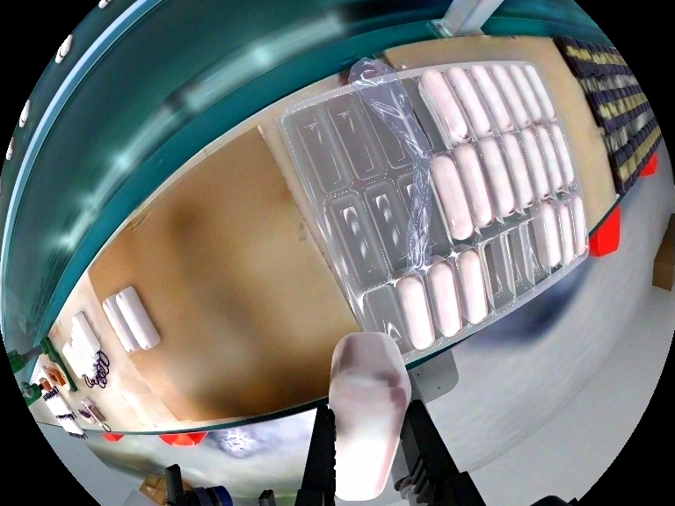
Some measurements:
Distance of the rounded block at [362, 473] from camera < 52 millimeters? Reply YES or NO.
NO.
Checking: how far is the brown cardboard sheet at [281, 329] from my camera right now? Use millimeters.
307
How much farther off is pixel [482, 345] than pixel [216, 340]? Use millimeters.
906
